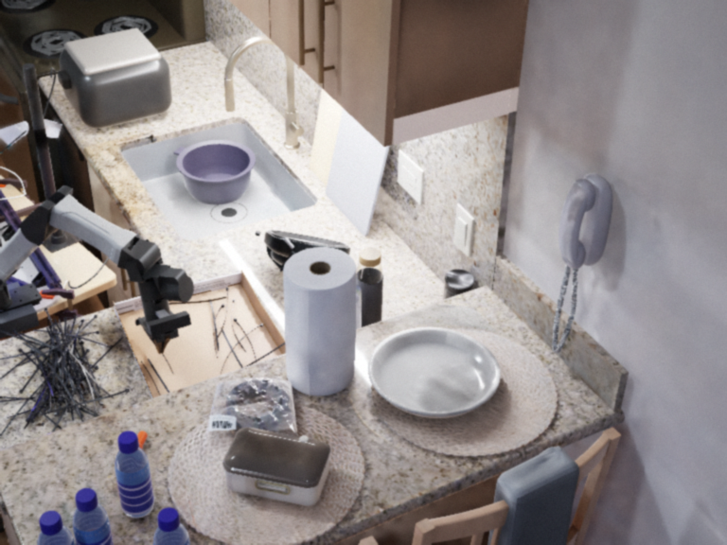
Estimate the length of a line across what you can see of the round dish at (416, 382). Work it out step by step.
Real size ≈ 27.8 cm
Edges: (368, 372), (500, 372)
Apparent size = 500 - 368 = 132 px
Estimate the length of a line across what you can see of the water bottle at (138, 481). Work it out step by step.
Real size ≈ 6.1 cm
Edges: (117, 485), (151, 480)
Apparent size = √((151 - 117)² + (485 - 480)²) = 34 px
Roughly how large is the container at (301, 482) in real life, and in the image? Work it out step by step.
Real size ≈ 19.5 cm
Edges: (226, 454), (327, 475)
Apparent size = √((327 - 226)² + (475 - 454)²) = 103 px
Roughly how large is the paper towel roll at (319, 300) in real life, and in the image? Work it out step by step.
Real size ≈ 31.6 cm
Edges: (319, 247), (319, 396)
Apparent size = 396 - 247 = 149 px
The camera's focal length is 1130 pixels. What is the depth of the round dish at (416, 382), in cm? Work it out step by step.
Depth = focal length · real size / apparent size = 1130 · 27.8 / 132 = 238.0 cm
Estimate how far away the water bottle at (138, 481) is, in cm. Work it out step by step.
Depth = focal length · real size / apparent size = 1130 · 6.1 / 34 = 202.7 cm
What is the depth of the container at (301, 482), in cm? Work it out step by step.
Depth = focal length · real size / apparent size = 1130 · 19.5 / 103 = 213.9 cm
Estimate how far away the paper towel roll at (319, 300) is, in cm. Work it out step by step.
Depth = focal length · real size / apparent size = 1130 · 31.6 / 149 = 239.7 cm
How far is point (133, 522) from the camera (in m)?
2.09
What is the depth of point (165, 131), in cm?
343.3
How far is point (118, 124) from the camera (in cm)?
346.4
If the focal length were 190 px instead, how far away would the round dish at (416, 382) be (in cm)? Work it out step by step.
Depth = focal length · real size / apparent size = 190 · 27.8 / 132 = 40.0 cm
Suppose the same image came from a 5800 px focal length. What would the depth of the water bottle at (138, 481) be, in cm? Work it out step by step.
Depth = focal length · real size / apparent size = 5800 · 6.1 / 34 = 1040.6 cm
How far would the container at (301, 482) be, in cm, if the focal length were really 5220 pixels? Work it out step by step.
Depth = focal length · real size / apparent size = 5220 · 19.5 / 103 = 988.3 cm
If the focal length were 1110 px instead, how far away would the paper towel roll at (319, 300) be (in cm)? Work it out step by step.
Depth = focal length · real size / apparent size = 1110 · 31.6 / 149 = 235.4 cm
